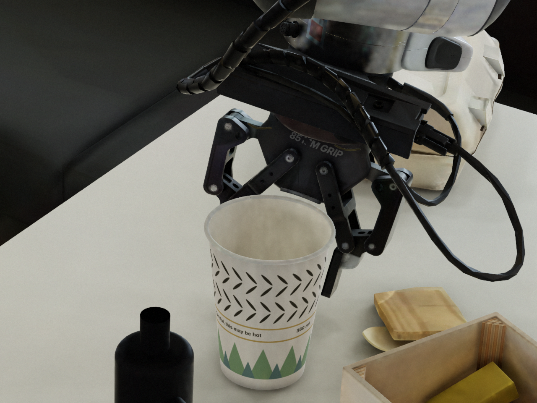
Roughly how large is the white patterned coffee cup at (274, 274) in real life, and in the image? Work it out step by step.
Actual size ~ 13.3 cm
Endpoints: (265, 194), (288, 385)
Size in pixels = sqrt((288 - 265)**2 + (385 - 194)**2) = 192 px
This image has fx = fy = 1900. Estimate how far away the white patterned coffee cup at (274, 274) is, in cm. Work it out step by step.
Distance = focal length * actual size / size in pixels = 1900 * 13.3 / 192 = 131.6 cm
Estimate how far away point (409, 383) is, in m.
1.278
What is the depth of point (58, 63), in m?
2.318
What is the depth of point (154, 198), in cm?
153.6
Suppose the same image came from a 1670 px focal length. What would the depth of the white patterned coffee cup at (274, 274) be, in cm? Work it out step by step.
Distance = focal length * actual size / size in pixels = 1670 * 13.3 / 192 = 115.7 cm
